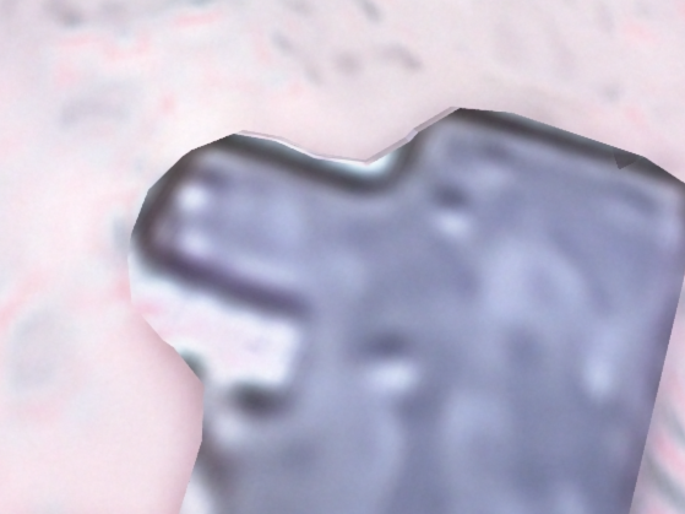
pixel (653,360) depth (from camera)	9.0 cm
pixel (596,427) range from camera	8.6 cm
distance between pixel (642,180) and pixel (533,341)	3.5 cm
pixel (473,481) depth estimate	8.4 cm
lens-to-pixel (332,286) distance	9.8 cm
